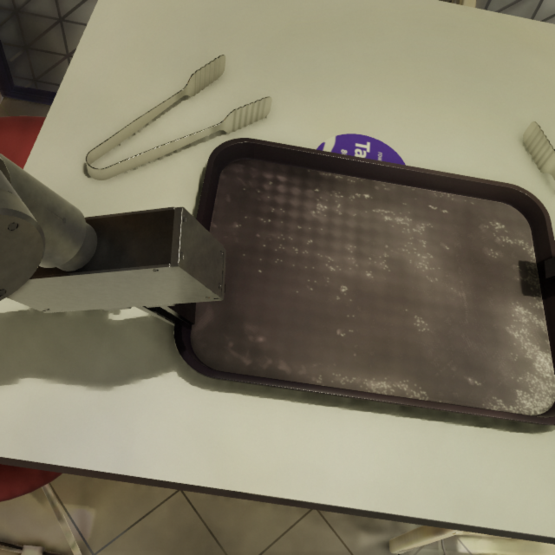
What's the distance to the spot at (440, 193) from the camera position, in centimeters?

around 73.9 cm

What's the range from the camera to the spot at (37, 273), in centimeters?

around 42.5 cm

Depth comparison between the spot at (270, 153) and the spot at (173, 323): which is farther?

the spot at (270, 153)

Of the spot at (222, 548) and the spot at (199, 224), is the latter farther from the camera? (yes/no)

no

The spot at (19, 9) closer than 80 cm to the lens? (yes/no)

no

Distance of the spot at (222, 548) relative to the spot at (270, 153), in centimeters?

around 84.1 cm

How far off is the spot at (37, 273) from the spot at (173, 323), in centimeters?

around 17.8 cm

